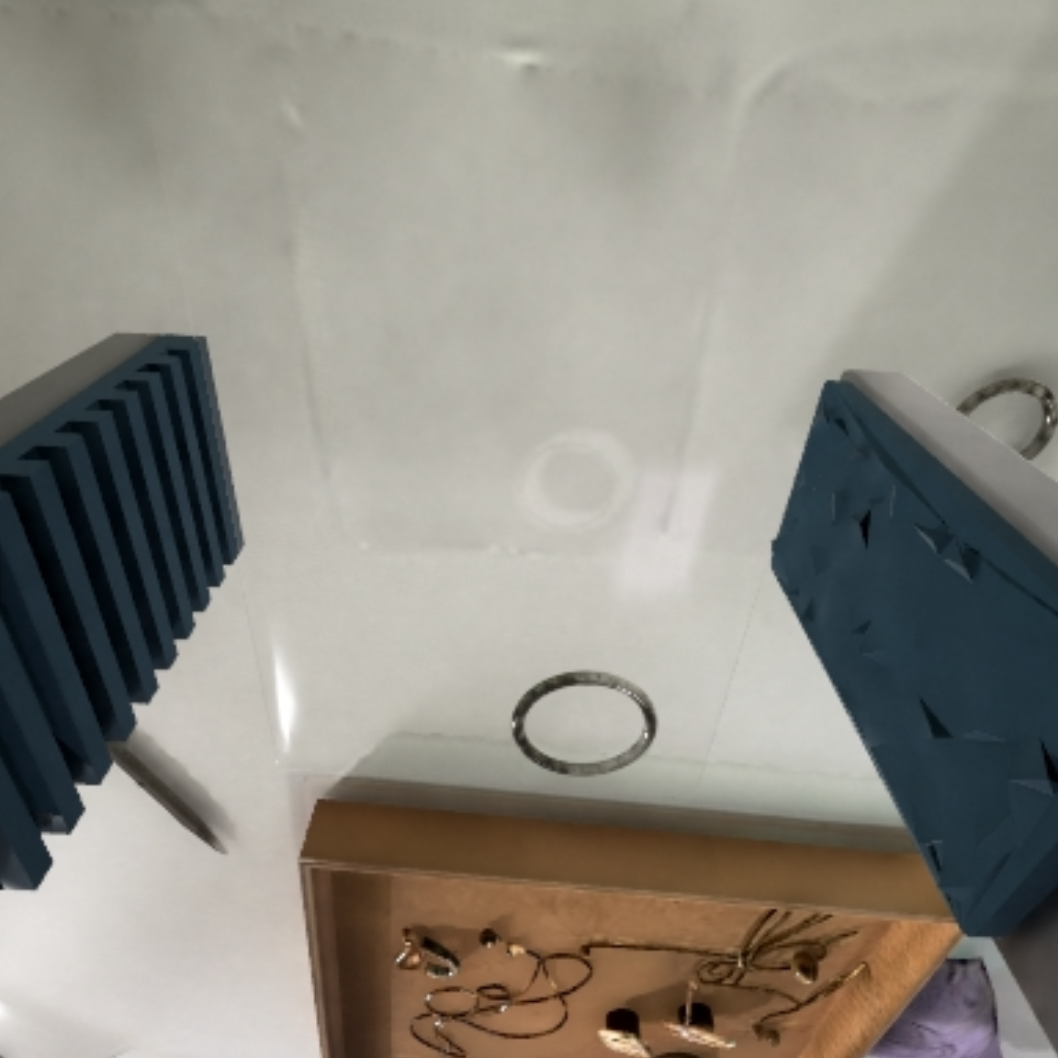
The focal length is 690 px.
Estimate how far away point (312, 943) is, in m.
0.183
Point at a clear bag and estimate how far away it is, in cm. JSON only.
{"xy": [571, 508], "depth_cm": 7.0}
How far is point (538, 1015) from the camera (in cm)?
23.0
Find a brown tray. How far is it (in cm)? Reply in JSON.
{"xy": [395, 866], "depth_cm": 16.4}
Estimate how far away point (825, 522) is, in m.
0.065
